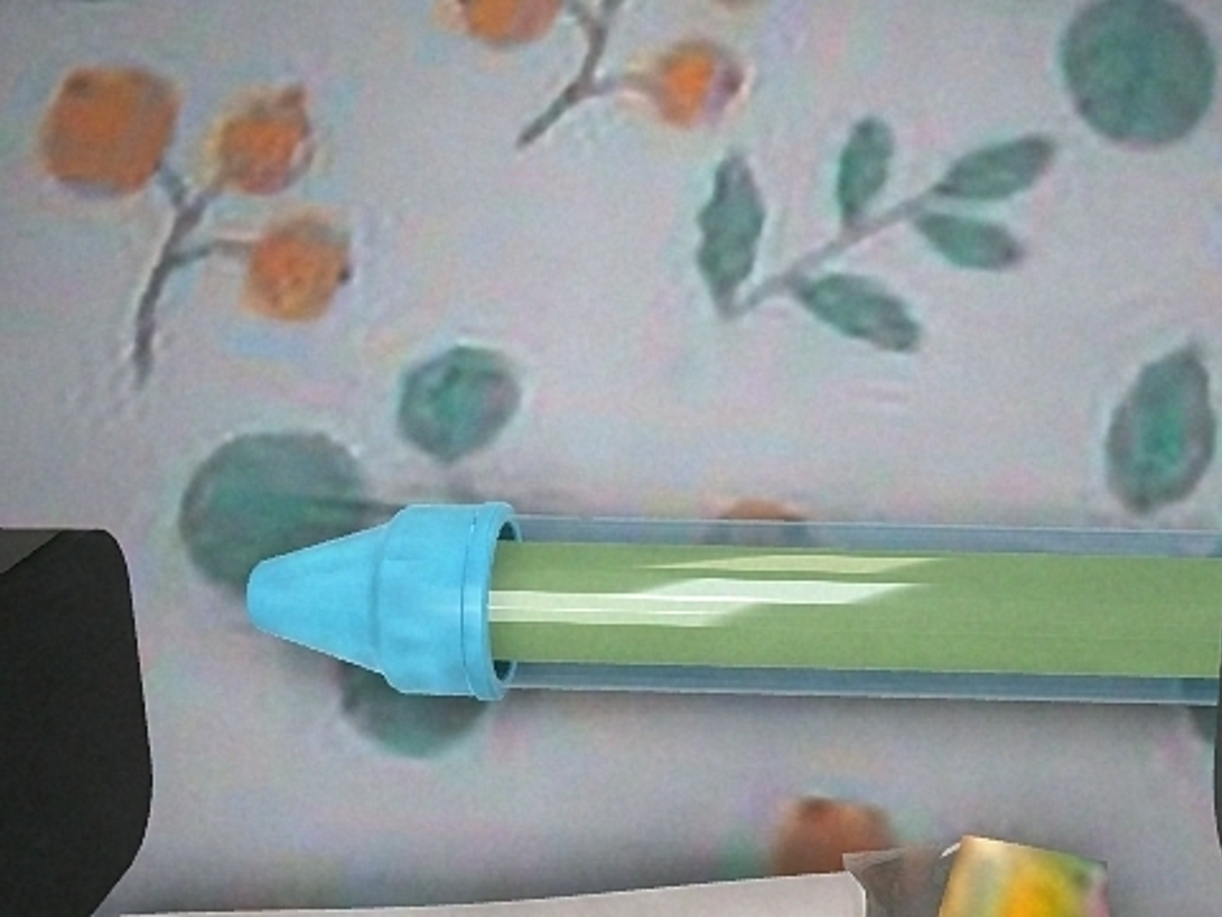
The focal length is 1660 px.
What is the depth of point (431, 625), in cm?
26.5
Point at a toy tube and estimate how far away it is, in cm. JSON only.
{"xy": [877, 620], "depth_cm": 26.5}
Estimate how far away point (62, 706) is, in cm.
9.4
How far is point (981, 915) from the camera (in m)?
0.273
